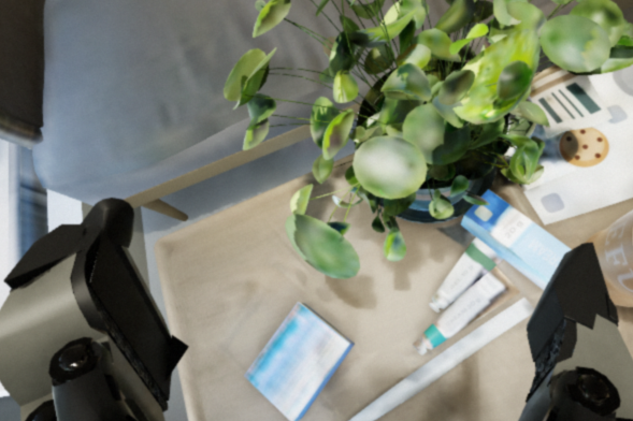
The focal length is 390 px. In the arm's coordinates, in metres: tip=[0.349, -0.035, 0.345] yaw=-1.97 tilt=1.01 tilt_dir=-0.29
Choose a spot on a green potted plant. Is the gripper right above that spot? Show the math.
Green potted plant: at (403, 162)
Spot straight below the gripper: (396, 297)
Offset right in the picture ≈ 0.018 m
Offset up in the picture ≈ 0.066 m
Picture right, in the arm's axes = (cos(yaw), sin(yaw)) = (cos(-1.97), sin(-1.97)) = (-0.389, -0.921)
Picture up, in the arm's axes = (-sin(yaw), cos(yaw)) = (0.921, -0.389)
Move = offset right × picture right + offset up × picture up = 0.018 × (-0.389, -0.921) + 0.066 × (0.921, -0.389) = (0.054, -0.042) m
Goal = tip + move = (0.349, -0.035) + (0.054, -0.042) = (0.403, -0.077) m
Length of the move = √(0.054² + (-0.042)²) = 0.068 m
Lined up (within 0.02 m)? 0.068 ≥ 0.02, so no
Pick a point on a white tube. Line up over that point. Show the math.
White tube: at (479, 266)
Spot straight below the gripper: (396, 297)
Offset right in the picture ≈ 0.092 m
Offset up in the picture ≈ 0.033 m
Picture right, in the arm's axes = (cos(yaw), sin(yaw)) = (cos(-1.97), sin(-1.97)) = (-0.389, -0.921)
Picture up, in the arm's axes = (-sin(yaw), cos(yaw)) = (0.921, -0.389)
Move = offset right × picture right + offset up × picture up = 0.092 × (-0.389, -0.921) + 0.033 × (0.921, -0.389) = (-0.005, -0.098) m
Goal = tip + move = (0.349, -0.035) + (-0.005, -0.098) = (0.344, -0.133) m
Length of the move = √((-0.005)² + (-0.098)²) = 0.098 m
Already lined up (within 0.02 m)? 0.098 ≥ 0.02, so no
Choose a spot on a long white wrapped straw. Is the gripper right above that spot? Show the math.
Long white wrapped straw: at (494, 324)
Spot straight below the gripper: (396, 297)
Offset right in the picture ≈ 0.102 m
Offset up in the picture ≈ -0.029 m
Picture right, in the arm's axes = (cos(yaw), sin(yaw)) = (cos(-1.97), sin(-1.97)) = (-0.389, -0.921)
Picture up, in the arm's axes = (-sin(yaw), cos(yaw)) = (0.921, -0.389)
Move = offset right × picture right + offset up × picture up = 0.102 × (-0.389, -0.921) + (-0.029) × (0.921, -0.389) = (-0.066, -0.083) m
Goal = tip + move = (0.349, -0.035) + (-0.066, -0.083) = (0.283, -0.118) m
Length of the move = √((-0.066)² + (-0.083)²) = 0.106 m
Lined up (within 0.02 m)? 0.106 ≥ 0.02, so no
